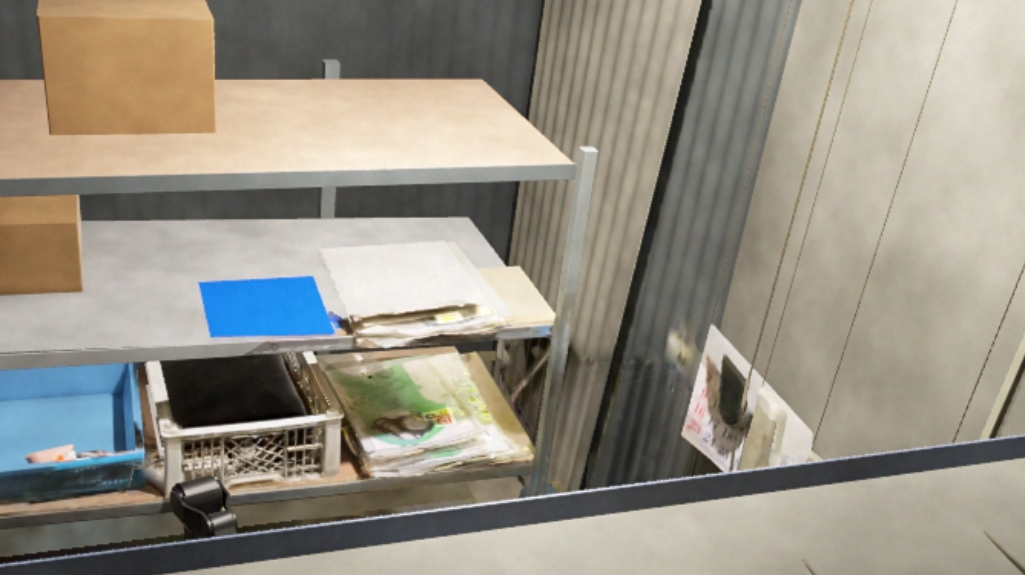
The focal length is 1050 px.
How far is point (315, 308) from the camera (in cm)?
197.8
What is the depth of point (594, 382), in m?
3.128
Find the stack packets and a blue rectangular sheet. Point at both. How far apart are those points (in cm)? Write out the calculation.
Stack packets: at (442, 459), depth ~ 207.9 cm
Blue rectangular sheet: at (250, 308), depth ~ 195.5 cm
Offset across the image ~ 46.2 cm
Depth offset = 207.9 - 195.5 = 12.4 cm
Total distance = sqrt(offset across the image**2 + depth offset**2) = sqrt(46.2**2 + 12.4**2) = 47.8 cm
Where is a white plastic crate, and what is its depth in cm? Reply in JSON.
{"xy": [332, 411], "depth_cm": 201.9}
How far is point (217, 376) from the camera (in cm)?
217.0
